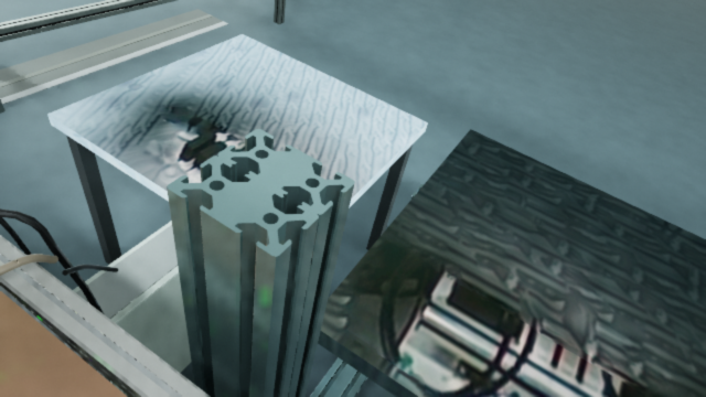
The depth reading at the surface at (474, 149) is 87.9 cm.
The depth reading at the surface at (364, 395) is 107.7 cm.
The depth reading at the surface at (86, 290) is 43.4 cm.
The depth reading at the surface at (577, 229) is 76.1 cm.
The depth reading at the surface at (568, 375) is 56.4 cm.
